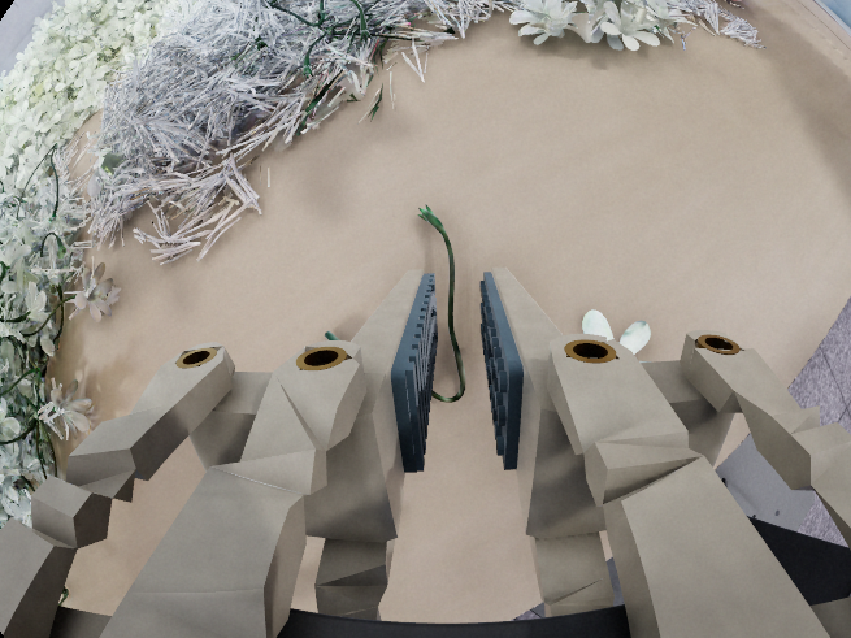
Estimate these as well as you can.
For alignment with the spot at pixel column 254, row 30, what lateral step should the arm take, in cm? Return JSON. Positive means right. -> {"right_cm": -9.7}
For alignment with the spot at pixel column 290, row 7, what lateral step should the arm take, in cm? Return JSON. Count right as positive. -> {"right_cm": -8.9}
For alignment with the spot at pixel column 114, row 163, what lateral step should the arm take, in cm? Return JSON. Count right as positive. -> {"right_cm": -17.9}
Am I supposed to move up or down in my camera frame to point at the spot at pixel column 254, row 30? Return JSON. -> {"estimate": "up"}
